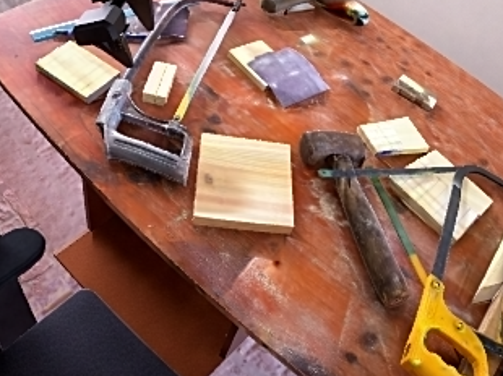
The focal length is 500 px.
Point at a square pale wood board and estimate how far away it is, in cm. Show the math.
Location: (232, 182)
Edge pixels: (196, 178), (291, 188)
Span in pixels = sqrt((291 - 196)**2 + (188 - 178)**2) = 96 px
True span ~ 12.2 cm
Distance from the camera = focal length * true span / span in pixels = 500 * 12.2 / 96 = 63.5 cm
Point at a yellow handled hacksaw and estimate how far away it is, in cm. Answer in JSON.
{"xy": [427, 316], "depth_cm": 54.0}
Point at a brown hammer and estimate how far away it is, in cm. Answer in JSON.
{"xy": [315, 149], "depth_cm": 67.3}
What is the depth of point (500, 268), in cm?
66.3
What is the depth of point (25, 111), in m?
0.613
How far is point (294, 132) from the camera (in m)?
0.741
